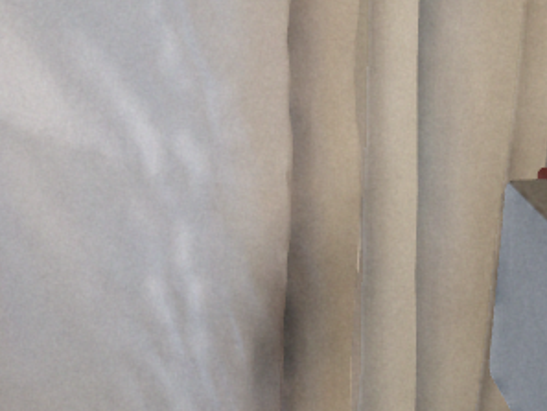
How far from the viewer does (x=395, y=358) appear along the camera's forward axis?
0.118 m

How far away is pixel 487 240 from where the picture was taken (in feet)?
0.374

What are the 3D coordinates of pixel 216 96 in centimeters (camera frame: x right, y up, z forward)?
(-0.6, 1.1, 8.9)

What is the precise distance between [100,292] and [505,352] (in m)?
0.056

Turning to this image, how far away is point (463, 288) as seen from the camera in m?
0.116

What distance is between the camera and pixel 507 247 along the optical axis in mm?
73

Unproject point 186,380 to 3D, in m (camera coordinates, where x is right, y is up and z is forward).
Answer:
(-0.011, -0.021, 0.108)

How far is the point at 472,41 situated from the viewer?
0.104m

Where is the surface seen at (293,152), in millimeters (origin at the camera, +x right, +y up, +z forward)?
(2, 6, 96)

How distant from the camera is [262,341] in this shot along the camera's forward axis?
0.333ft

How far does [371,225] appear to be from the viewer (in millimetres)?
111

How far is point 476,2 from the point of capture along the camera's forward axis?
0.102 metres

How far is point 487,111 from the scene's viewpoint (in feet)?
0.351
